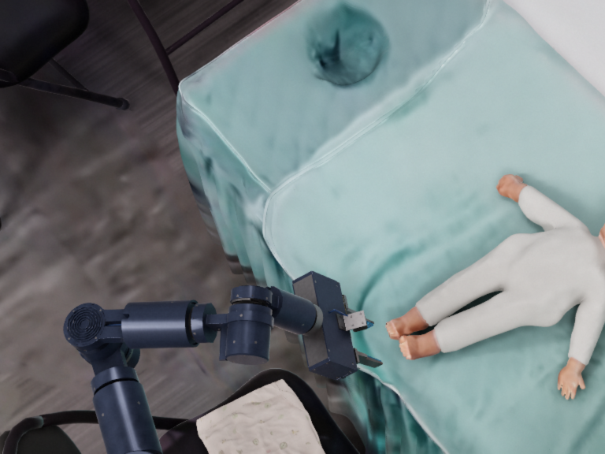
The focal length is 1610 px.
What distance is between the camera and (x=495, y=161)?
2.926m

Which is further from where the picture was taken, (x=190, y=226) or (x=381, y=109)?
(x=190, y=226)

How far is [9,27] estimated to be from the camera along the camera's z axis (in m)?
3.553

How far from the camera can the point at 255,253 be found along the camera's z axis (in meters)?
3.240

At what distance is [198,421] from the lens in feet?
9.856

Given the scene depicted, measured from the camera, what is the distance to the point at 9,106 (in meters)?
3.969

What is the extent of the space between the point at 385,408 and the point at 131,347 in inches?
25.14

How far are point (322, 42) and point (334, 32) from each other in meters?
0.030

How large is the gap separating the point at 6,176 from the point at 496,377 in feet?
5.224

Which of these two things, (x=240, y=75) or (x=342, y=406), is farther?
(x=342, y=406)

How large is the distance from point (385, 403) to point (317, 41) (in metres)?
0.720

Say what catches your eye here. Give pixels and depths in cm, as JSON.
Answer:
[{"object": "baby doll", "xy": [534, 267], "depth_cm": 269.8}]

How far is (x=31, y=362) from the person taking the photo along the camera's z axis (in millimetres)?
3612

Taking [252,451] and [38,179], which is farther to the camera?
[38,179]

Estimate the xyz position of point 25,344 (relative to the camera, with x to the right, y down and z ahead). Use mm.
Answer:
(-628, 265, 3638)

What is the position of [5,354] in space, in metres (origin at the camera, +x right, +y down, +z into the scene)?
(-0.674, 0.288, 3.633)

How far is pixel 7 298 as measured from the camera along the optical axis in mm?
3703

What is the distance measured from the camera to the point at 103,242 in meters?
3.738
